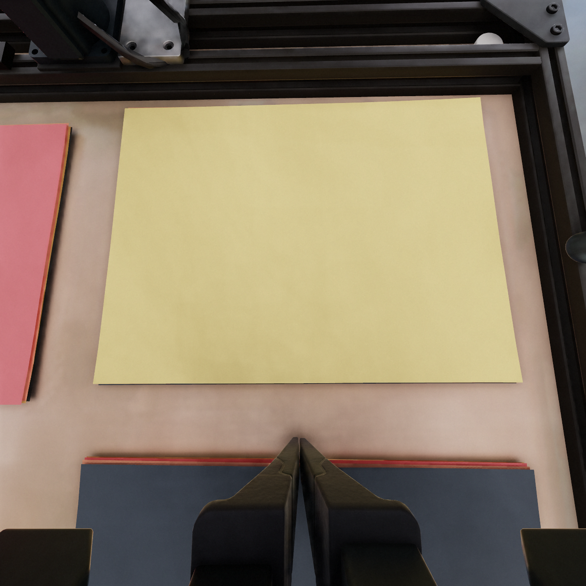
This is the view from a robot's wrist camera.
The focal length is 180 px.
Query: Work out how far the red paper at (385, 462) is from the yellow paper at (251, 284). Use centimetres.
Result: 15.6 centimetres
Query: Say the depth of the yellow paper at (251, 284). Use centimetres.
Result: 13.6 centimetres
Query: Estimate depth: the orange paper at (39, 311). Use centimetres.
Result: 13.8 centimetres
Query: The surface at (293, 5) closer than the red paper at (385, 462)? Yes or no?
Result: No
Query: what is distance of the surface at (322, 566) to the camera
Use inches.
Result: 2.5 inches
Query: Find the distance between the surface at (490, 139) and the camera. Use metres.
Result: 0.152 metres
